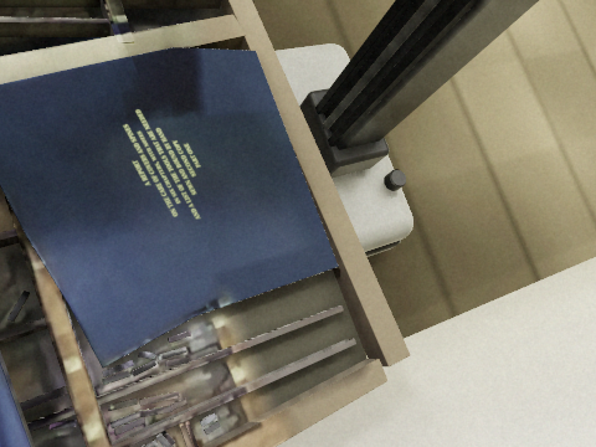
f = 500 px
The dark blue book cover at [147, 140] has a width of 0.250 m.
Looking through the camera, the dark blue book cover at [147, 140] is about 0.418 m away.
